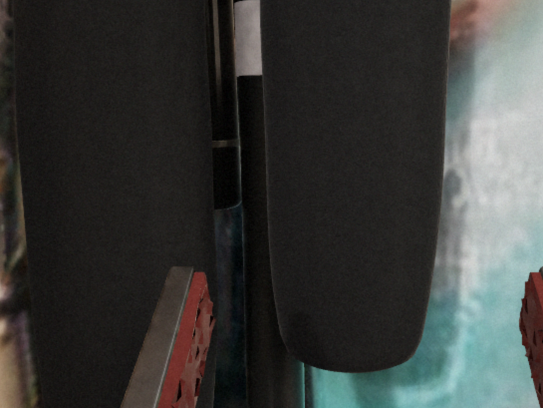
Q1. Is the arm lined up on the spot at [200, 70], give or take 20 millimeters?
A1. no

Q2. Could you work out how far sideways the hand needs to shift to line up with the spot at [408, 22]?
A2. right by 12 millimeters

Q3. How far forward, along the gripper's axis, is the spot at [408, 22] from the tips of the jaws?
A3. 61 millimeters

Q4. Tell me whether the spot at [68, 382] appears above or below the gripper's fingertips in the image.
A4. below

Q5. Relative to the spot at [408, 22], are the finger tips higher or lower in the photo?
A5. lower

